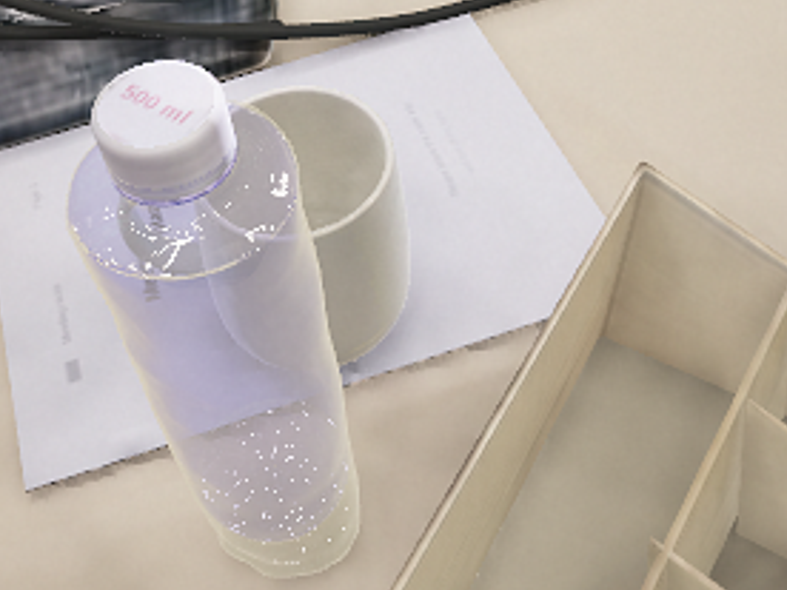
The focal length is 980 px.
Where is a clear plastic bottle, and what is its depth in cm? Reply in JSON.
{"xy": [203, 332], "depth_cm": 23.5}
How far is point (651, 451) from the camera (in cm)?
39.8
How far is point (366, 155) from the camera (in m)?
0.43
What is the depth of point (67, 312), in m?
0.47
